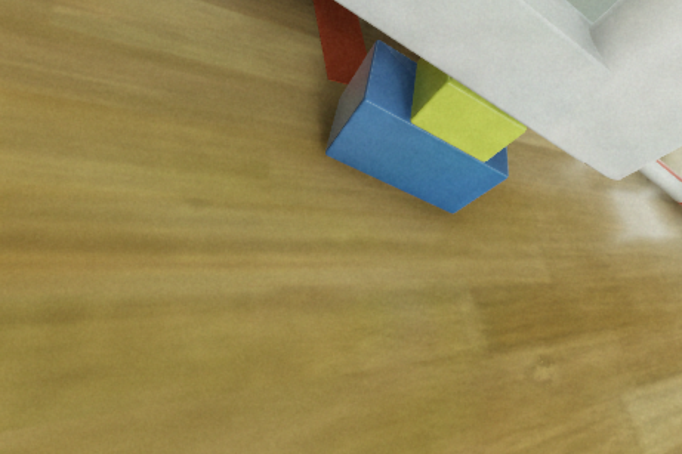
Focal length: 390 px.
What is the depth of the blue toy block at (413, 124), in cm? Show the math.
True span ≈ 6.7 cm
Edges: (343, 92), (508, 169)
Span in pixels = √((508 − 343)² + (169 − 92)²) = 182 px
Depth = focal length × true span / span in pixels = 390 × 6.7 / 182 = 14.4 cm
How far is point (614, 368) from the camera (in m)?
0.177
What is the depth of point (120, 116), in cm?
11.2
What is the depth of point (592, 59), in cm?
9.8
